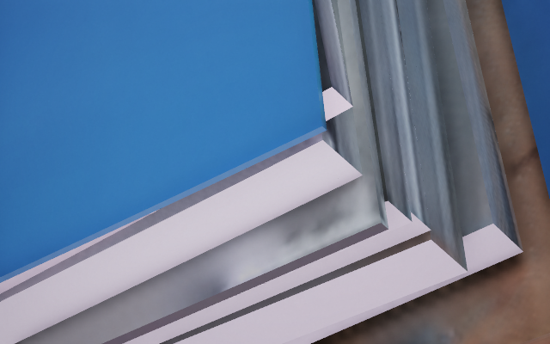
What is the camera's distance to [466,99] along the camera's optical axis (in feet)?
2.482

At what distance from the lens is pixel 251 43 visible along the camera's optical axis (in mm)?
674

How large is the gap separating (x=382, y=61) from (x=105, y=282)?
0.129 meters

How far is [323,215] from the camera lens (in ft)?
2.233

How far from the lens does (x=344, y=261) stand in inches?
28.03

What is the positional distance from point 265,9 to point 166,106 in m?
0.048

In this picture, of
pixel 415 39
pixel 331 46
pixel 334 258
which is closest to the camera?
pixel 331 46

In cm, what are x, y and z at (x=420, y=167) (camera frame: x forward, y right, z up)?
(71.5, 5.3, 0.2)

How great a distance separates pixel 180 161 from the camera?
0.669 metres

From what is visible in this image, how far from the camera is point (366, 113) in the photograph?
0.691m

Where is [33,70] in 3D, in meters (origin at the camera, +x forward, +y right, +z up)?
(0.733, -0.089, 0.037)

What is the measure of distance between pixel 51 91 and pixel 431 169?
0.465ft

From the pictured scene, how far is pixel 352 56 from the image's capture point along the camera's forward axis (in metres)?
0.705

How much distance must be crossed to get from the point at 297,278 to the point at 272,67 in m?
0.093

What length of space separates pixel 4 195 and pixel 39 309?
0.145ft

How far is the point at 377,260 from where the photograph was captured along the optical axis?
2.322 ft

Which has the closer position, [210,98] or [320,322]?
[210,98]

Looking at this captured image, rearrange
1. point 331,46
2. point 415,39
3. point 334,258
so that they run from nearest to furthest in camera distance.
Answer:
point 331,46 < point 334,258 < point 415,39

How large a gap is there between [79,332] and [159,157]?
3.38 inches

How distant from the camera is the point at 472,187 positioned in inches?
28.93

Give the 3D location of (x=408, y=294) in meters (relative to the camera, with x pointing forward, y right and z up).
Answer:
(0.728, 0.049, -0.045)

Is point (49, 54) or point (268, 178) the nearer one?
point (268, 178)

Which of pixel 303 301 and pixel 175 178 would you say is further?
pixel 303 301
